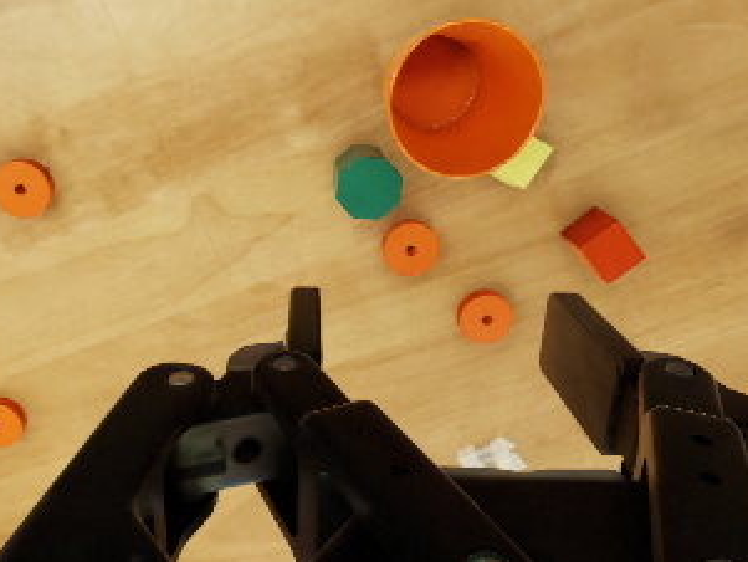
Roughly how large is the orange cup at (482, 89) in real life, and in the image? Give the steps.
Real size ≈ 7.7 cm
Opposite edges: (393, 134), (538, 61)
Apparent size = √((538 - 393)² + (134 - 61)²) = 162 px
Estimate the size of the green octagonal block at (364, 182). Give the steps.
Real size ≈ 4.4 cm
Opposite edges: (342, 154), (387, 210)
Apparent size = √((387 - 342)² + (210 - 154)²) = 72 px
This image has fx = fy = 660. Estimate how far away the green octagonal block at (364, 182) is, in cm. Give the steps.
Depth = focal length × real size / apparent size = 660 × 4.4 / 72 = 40.3 cm
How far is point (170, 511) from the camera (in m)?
0.117
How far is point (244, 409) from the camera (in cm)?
11.7
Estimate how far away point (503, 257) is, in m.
0.439
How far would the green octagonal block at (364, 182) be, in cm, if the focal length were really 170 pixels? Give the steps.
Depth = focal length × real size / apparent size = 170 × 4.4 / 72 = 10.4 cm
